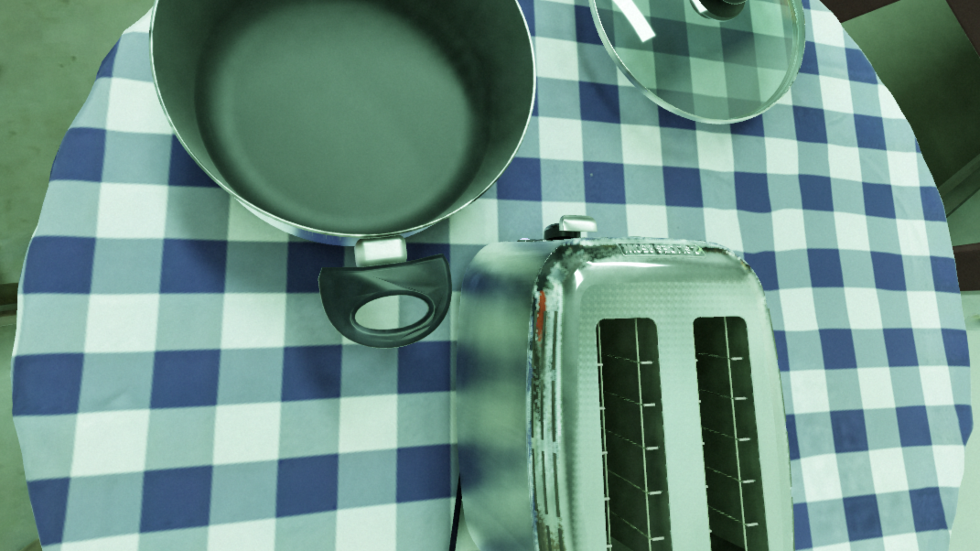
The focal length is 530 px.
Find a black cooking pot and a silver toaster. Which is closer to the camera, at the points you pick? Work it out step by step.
Black cooking pot: pixel (341, 54), depth: about 44.9 cm
Silver toaster: pixel (660, 504), depth: about 27.8 cm
Comparison: 27.8 < 44.9
Answer: silver toaster
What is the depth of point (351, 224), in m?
0.426
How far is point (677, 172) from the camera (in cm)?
52.8
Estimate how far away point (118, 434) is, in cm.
36.3
